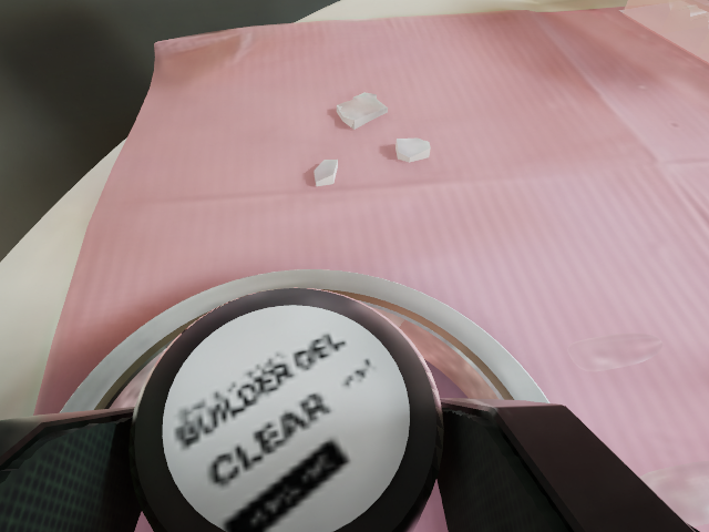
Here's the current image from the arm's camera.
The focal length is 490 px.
viewer distance to the small white scrap at 359,108: 16.8 cm
camera-nearest of the spot at 214,381 and the clear fake nail at 626,344: The spot at 214,381
camera depth of the spot at 234,519: 4.9 cm
the spot at 230,350 depth value: 6.1 cm
the spot at 551,491 observed depth: 3.4 cm
the spot at 392,333 z distance from camera: 6.4 cm
the spot at 112,500 depth from viewpoint: 5.5 cm
the spot at 36,476 distance from viewpoint: 4.1 cm
